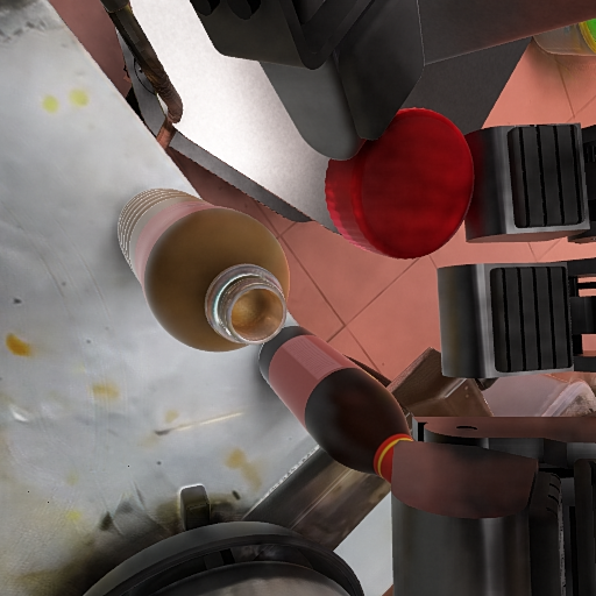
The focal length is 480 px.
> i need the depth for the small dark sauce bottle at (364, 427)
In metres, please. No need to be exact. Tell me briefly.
Looks like 0.34 metres.
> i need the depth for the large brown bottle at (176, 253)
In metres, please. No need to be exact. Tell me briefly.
Looks like 0.21 metres.
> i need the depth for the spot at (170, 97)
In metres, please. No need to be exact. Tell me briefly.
Looks like 0.45 metres.
